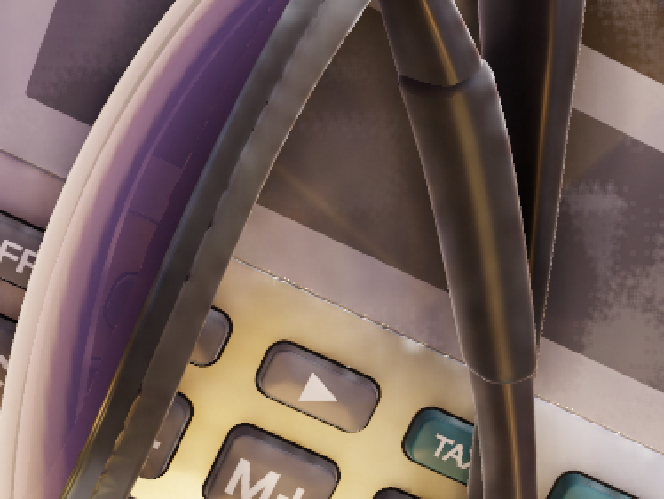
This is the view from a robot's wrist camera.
nearest pick (the point at (579, 473), the black sunglasses @ (190, 162)) ... the black sunglasses @ (190, 162)
the point at (629, 15) distance from lens ... 7 centimetres
the point at (75, 66) distance to camera ... 8 centimetres
